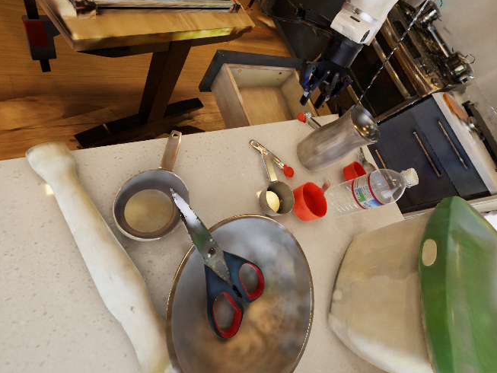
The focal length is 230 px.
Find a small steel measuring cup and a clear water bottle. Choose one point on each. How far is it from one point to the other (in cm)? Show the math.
Small steel measuring cup: pixel (269, 202), depth ~ 43.6 cm
Clear water bottle: pixel (364, 194), depth ~ 41.1 cm
Difference in the image plane ~ 17.0 cm
Depth difference = 43.6 - 41.1 = 2.5 cm
Total distance = sqrt(difference in the image plane**2 + depth difference**2) = sqrt(17.0**2 + 2.5**2) = 17.2 cm
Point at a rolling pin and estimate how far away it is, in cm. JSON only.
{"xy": [135, 301], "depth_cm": 24.8}
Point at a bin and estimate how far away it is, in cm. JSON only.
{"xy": [383, 289], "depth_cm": 34.7}
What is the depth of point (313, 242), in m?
0.459
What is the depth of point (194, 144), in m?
0.398
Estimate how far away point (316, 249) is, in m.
0.456
